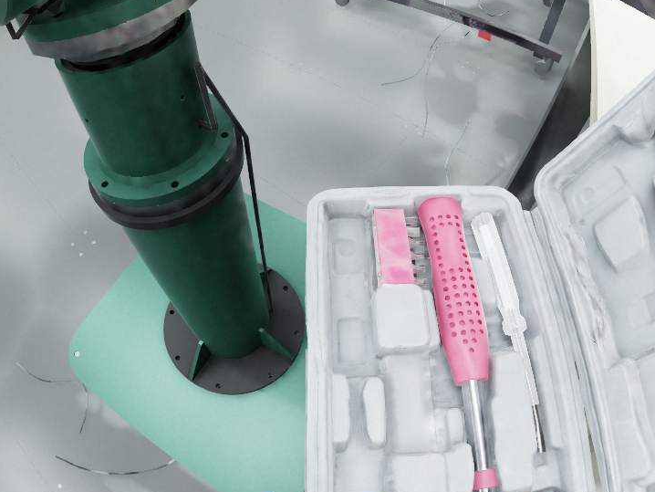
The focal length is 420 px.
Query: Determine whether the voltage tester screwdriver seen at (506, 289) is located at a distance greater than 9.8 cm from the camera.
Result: Yes
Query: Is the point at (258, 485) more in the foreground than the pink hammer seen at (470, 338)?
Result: No
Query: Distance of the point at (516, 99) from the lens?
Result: Approx. 147.2 cm
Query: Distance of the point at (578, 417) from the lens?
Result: Approx. 15.2 cm
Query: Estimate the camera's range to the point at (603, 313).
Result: Approx. 17.0 cm
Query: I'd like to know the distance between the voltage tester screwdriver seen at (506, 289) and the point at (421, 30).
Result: Approx. 183.9 cm
